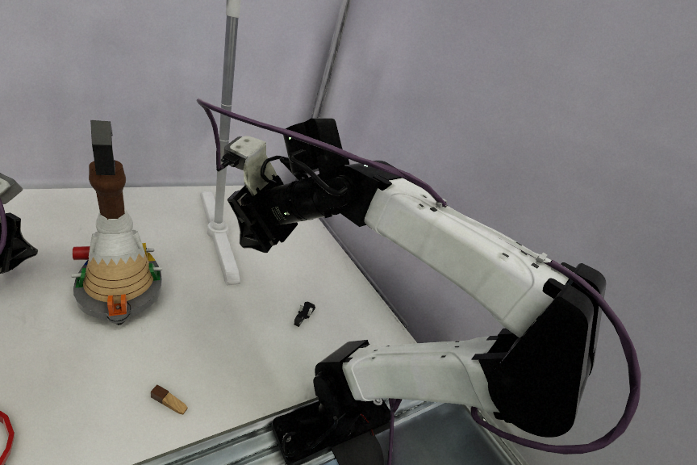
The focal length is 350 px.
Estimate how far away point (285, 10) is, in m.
0.883
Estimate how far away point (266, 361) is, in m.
0.629
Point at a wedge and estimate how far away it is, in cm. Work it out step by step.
Location: (176, 403)
Edge pixels: (152, 389), (186, 410)
Size in the image = √((186 - 152)² + (410 - 389)²) = 40 px
True size ≈ 5.9 cm
Depth = focal length · true size / size in the image = 350 · 5.9 / 40 = 51.6 cm
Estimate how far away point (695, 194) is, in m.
0.398
